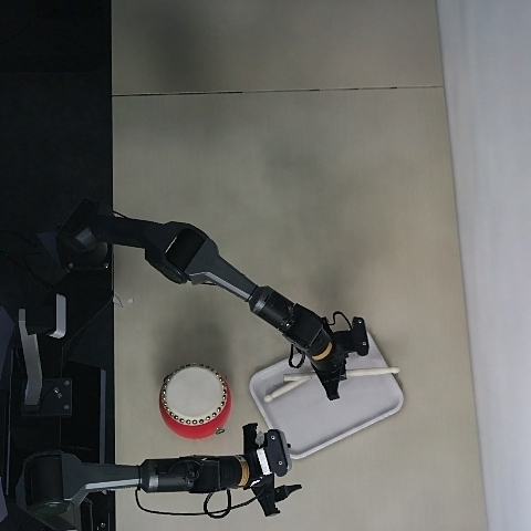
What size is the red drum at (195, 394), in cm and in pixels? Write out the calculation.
Actual span: about 14.7 cm
Endpoints: (195, 362), (195, 440)
Span in pixels = 440 - 362 = 78 px
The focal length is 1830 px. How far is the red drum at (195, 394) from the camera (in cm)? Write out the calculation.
Distance from the camera = focal length * actual span / span in pixels = 1830 * 14.7 / 78 = 344.9 cm
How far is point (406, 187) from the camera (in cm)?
378.6
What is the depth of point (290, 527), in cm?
347.9
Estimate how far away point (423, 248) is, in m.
3.733
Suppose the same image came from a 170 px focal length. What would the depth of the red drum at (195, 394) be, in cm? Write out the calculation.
Distance from the camera = focal length * actual span / span in pixels = 170 * 14.7 / 78 = 32.0 cm
